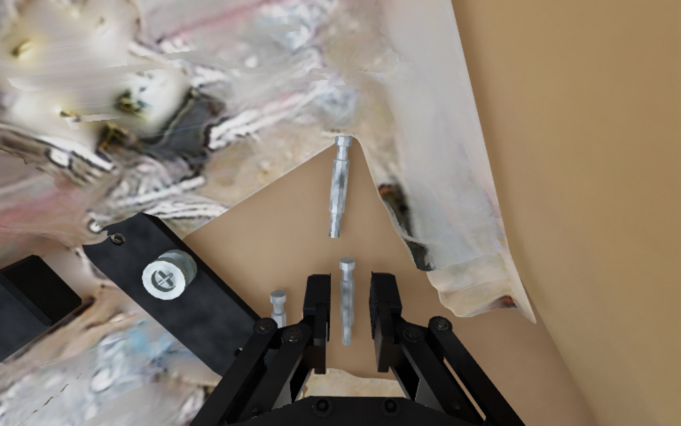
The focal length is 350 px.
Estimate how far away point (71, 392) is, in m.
0.132
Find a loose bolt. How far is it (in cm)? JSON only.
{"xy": [347, 335], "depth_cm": 14.4}
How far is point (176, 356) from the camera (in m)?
0.144
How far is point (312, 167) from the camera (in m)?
0.130
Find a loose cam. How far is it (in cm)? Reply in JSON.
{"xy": [158, 277], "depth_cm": 12.1}
